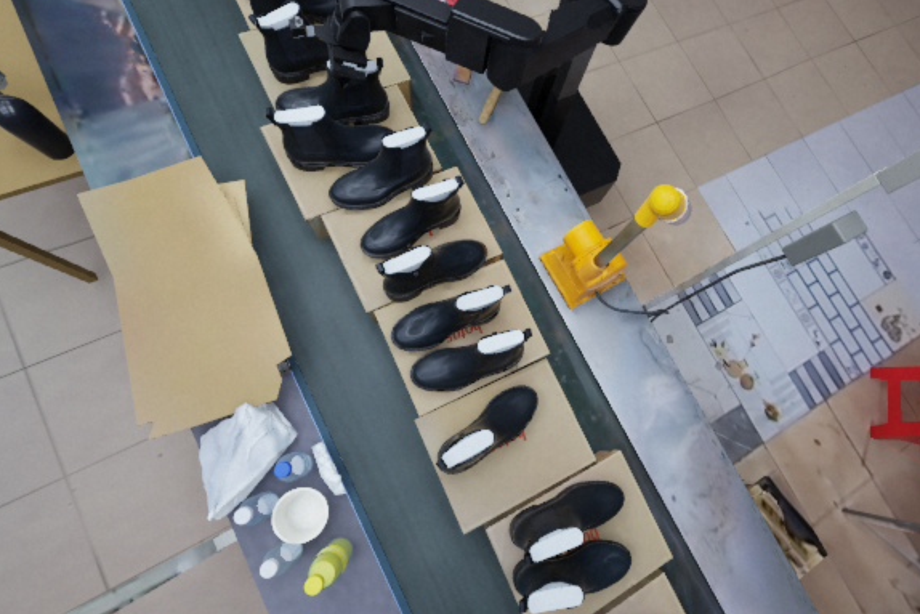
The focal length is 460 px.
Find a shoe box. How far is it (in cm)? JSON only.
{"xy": [523, 467], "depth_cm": 100.5}
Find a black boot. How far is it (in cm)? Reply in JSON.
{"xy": [467, 254], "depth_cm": 104.8}
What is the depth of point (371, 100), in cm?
106.5
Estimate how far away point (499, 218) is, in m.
1.279
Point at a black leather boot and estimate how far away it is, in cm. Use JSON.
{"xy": [311, 138], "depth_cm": 98.1}
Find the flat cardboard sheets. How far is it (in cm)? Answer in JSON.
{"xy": [193, 335], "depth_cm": 98.0}
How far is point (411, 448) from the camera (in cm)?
109.1
